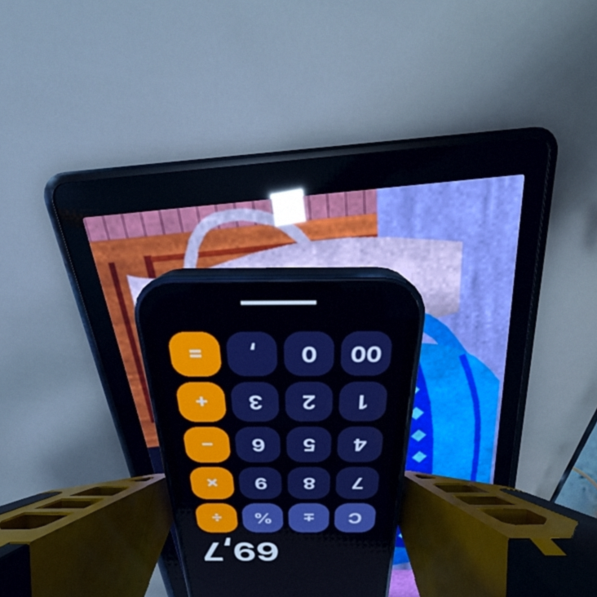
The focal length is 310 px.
The estimated distance from the black smartphone at x=277, y=494 to pixel x=420, y=298 is 3 in.
The estimated distance from pixel x=540, y=348 to pixel x=189, y=409 is 6 in.
The estimated distance from pixel x=201, y=502 to pixel x=72, y=404 is 3 in.
The estimated distance from pixel x=517, y=368 to pixel x=122, y=119 is 7 in.
The depth of the black smartphone at x=277, y=494 is 4 in.
Seen from the camera, pixel x=189, y=409 lies at a depth of 4 in.
